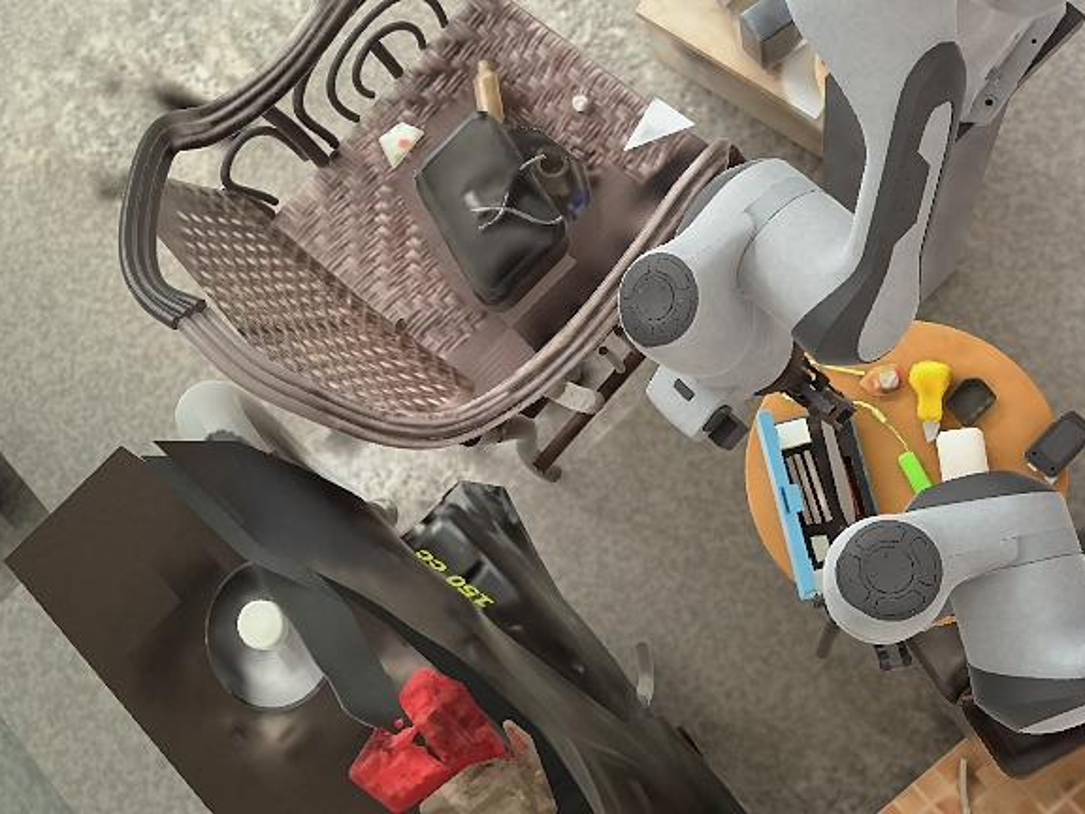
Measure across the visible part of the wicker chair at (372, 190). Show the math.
True size ≈ 73.3 cm
Opposite edges: (222, 95), (642, 363)
Size in the image = sqrt((642 - 222)^2 + (363 - 95)^2) = 498 px
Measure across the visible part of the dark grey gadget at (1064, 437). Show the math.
True size ≈ 6.9 cm
Opposite edges: (1036, 470), (1082, 417)
Size in the image = sqrt((1082 - 1036)^2 + (470 - 417)^2) = 70 px
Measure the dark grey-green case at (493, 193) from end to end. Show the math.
True size ≈ 23.2 cm
Opposite edges: (440, 141), (559, 259)
Size in the image = sqrt((559 - 440)^2 + (259 - 141)^2) = 168 px
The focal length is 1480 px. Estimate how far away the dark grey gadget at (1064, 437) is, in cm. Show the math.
Depth = focal length * true size / size in the image = 1480 * 6.9 / 70 = 145.9 cm
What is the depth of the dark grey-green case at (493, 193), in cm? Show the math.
Depth = focal length * true size / size in the image = 1480 * 23.2 / 168 = 204.4 cm
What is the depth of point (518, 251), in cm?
198.0
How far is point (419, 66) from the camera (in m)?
2.15
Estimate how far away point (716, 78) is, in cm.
234.4
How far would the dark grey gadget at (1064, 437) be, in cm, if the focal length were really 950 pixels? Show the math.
Depth = focal length * true size / size in the image = 950 * 6.9 / 70 = 93.6 cm
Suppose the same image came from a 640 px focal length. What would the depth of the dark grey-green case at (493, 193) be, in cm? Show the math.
Depth = focal length * true size / size in the image = 640 * 23.2 / 168 = 88.4 cm
